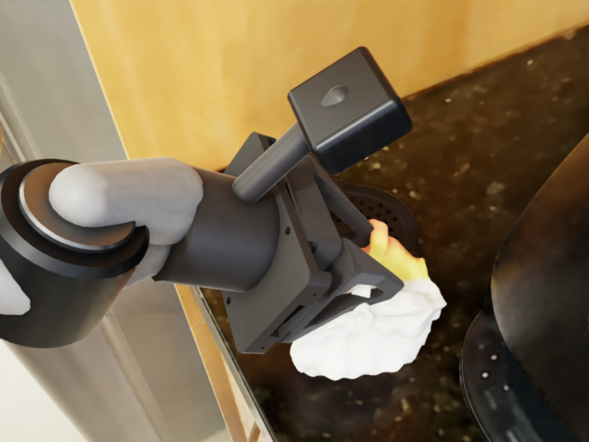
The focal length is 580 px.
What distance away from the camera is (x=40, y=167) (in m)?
0.211

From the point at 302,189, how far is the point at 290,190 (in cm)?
1.5

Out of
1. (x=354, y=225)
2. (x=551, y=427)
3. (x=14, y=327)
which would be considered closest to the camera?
(x=14, y=327)

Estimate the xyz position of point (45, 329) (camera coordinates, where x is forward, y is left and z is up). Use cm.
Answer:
(21.3, 9.1, -3.9)

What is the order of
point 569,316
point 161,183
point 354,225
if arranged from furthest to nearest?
point 354,225 > point 569,316 > point 161,183

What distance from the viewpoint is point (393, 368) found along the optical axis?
15.38 inches

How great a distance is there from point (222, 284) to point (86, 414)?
776 millimetres

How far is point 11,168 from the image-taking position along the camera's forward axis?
0.690 feet

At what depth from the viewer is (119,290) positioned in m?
0.222

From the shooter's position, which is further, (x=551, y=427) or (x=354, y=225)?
(x=551, y=427)

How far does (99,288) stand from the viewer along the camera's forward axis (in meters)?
0.206

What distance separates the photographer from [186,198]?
9.68 inches

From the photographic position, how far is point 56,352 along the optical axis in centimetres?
77.2

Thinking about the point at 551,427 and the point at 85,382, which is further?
the point at 85,382

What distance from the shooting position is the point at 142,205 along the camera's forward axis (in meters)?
0.220

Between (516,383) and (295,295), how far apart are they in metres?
0.218

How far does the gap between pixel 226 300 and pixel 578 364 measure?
0.170 m

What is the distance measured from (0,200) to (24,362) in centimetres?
64.7

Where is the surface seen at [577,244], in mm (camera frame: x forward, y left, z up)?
(247, -120, -10)

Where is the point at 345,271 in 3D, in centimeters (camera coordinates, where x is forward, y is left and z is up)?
(28.0, -2.5, -2.4)

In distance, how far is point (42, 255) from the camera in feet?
0.628

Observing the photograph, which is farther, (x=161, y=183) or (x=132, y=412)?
(x=132, y=412)

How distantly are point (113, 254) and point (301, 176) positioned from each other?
0.414 ft
